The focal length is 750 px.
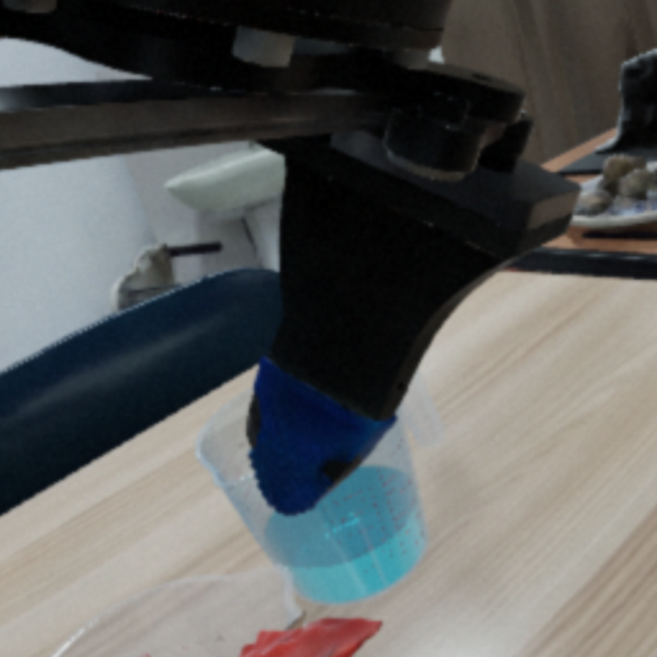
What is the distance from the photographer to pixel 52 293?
1976 mm

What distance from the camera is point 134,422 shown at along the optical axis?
2.199 ft

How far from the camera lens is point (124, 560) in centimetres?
42.3

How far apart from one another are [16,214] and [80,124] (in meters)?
2.004

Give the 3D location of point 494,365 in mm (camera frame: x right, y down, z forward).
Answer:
(110, 25, 492)

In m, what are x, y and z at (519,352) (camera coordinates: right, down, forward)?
(0.129, 0.017, 0.496)

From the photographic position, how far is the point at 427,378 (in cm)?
51.0

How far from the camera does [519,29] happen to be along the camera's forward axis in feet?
4.485

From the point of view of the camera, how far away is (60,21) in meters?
0.074

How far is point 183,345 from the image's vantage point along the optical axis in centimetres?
68.9

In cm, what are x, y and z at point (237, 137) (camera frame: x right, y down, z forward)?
(-1.2, -2.4, 9.4)

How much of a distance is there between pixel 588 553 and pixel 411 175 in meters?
0.234

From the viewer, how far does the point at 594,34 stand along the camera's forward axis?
1315mm

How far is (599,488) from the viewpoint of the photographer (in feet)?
1.098
